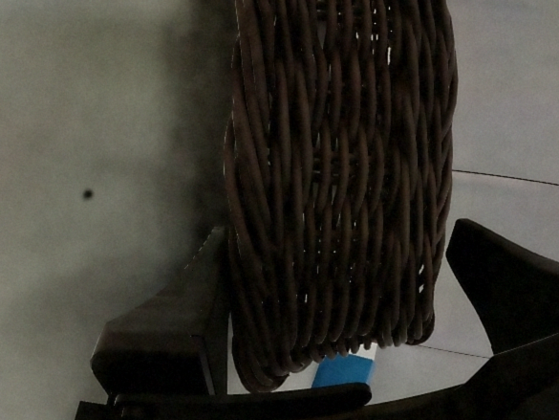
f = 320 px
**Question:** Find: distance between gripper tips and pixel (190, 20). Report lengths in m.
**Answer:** Pixel (190, 20) is located 0.108 m from the end effector's fingertips.

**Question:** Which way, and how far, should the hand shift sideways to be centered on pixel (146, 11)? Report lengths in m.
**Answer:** To be in line with pixel (146, 11), the fingertips should slide 0.074 m left.

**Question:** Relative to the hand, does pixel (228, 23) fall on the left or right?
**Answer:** Relative to the gripper, pixel (228, 23) is on the left.

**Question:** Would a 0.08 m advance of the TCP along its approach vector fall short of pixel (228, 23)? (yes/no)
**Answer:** No.

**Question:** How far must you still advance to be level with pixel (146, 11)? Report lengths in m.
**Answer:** The axial distance from the jaws to pixel (146, 11) is 0.005 m.

